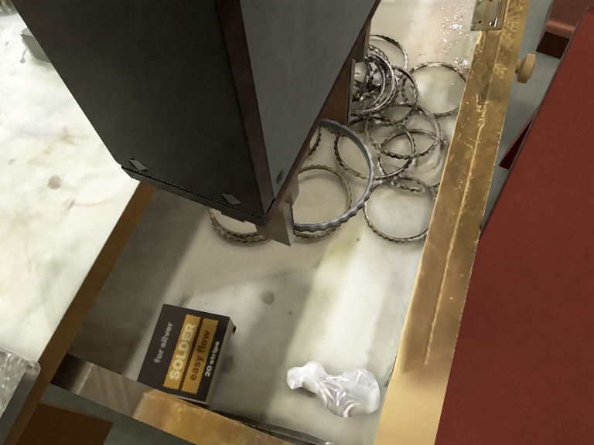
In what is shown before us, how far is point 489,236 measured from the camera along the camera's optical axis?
638 mm

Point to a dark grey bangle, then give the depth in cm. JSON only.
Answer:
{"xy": [355, 140], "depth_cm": 25.4}

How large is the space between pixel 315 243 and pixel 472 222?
0.139m

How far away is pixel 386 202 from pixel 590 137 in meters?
0.405

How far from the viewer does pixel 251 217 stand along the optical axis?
13.3 cm

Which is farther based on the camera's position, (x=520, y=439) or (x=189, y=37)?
(x=520, y=439)

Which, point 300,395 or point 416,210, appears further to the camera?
point 416,210

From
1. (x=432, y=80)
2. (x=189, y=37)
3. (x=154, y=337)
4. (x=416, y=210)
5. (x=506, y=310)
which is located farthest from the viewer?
(x=506, y=310)

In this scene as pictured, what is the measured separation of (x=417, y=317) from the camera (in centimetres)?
32.0

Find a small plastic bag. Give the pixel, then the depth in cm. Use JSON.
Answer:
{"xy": [349, 394], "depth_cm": 36.8}

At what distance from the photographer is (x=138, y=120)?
11.2 centimetres

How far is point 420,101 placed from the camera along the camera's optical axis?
500 millimetres

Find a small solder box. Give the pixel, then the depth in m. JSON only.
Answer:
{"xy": [193, 348], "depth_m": 0.384}

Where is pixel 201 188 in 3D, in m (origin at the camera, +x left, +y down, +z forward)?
(0.024, -0.009, 0.129)

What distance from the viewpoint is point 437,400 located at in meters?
0.298

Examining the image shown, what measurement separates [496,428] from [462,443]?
3.9cm

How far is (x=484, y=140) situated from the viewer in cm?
37.4

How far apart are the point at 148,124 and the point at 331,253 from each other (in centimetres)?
33.3

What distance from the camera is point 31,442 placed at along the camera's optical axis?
1.031 ft

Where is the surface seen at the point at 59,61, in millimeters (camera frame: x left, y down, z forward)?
(47, -32, 103)
